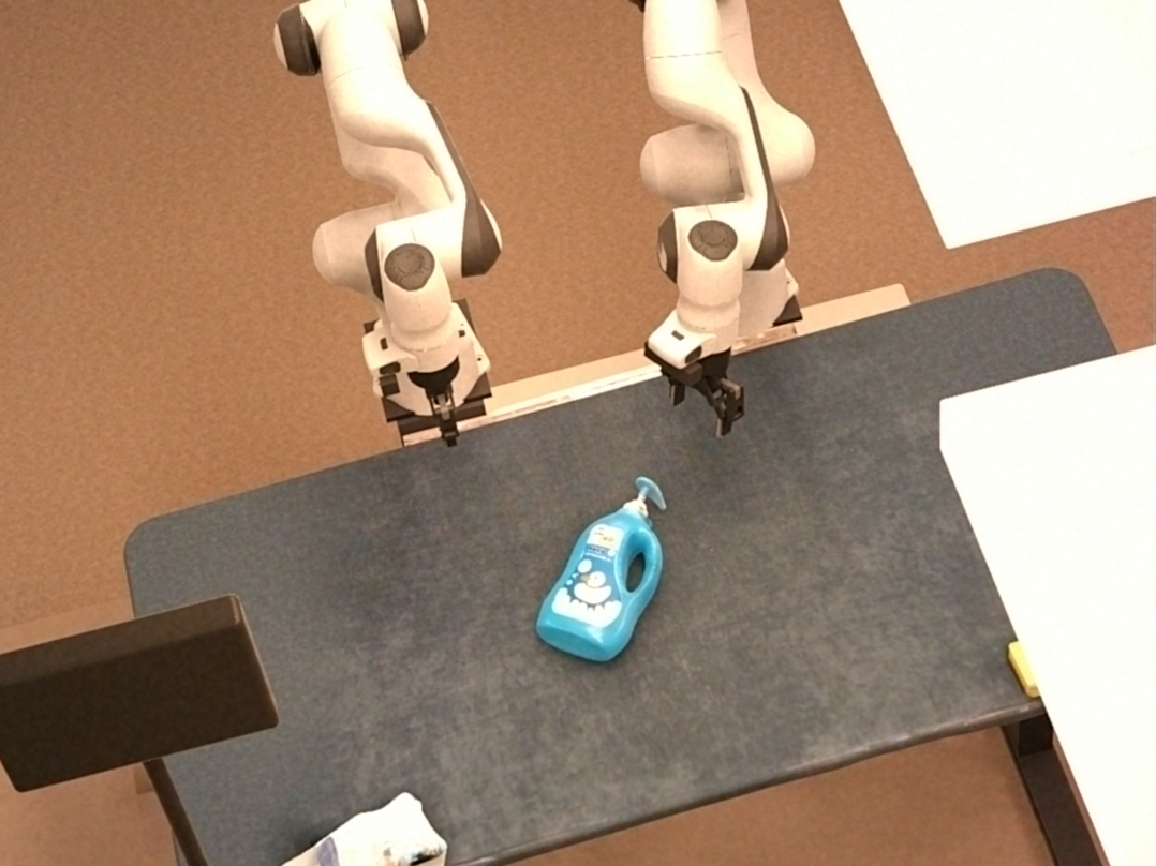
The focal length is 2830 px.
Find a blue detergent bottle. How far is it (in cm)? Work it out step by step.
Pixel: (602, 625)
Edges: (574, 548), (653, 590)
Apparent size = √((653 − 574)² + (590 − 548)²) = 89 px
Actual size ≈ 13.4 cm
Distance from the camera = focal length × actual size / apparent size = 2830 × 13.4 / 89 = 426.1 cm
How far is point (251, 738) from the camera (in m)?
4.10
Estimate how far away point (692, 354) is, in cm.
392.3
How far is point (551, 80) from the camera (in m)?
5.84
